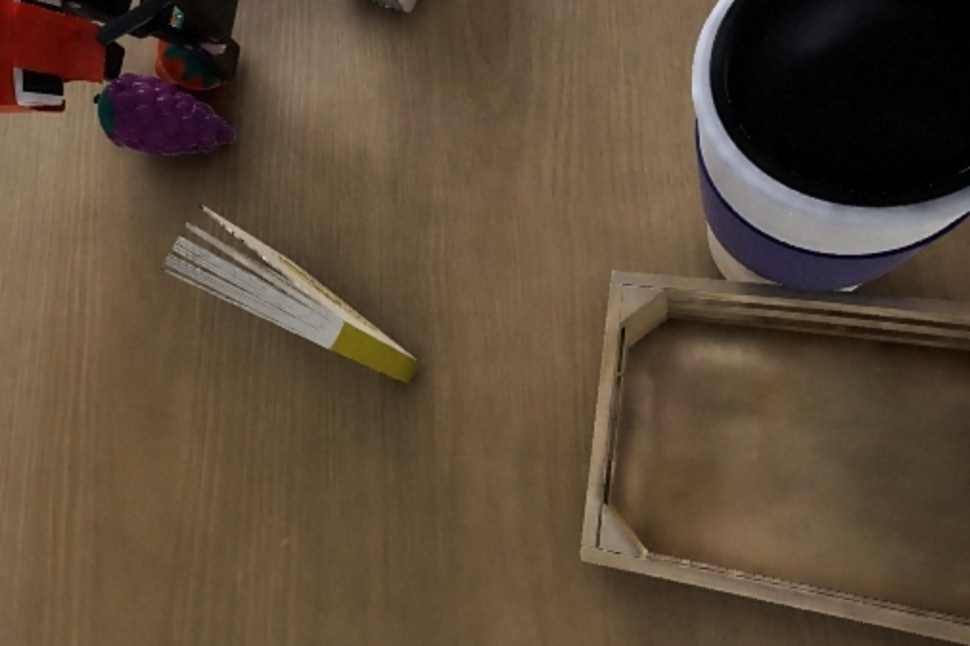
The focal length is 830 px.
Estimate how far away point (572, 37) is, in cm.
42.8
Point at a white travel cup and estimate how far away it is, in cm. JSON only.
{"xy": [831, 250], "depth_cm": 24.4}
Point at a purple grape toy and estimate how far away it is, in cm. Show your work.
Pixel: (161, 106)
Opposite edges: (93, 100), (234, 137)
Apparent size = sqrt((234 - 93)^2 + (137 - 100)^2) = 146 px
True size: about 8.1 cm
Depth = focal length * true size / apparent size = 830 * 8.1 / 146 = 46.0 cm
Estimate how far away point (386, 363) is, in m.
0.366
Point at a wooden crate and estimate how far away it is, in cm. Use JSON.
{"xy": [804, 480], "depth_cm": 33.5}
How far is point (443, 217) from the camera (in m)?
0.422
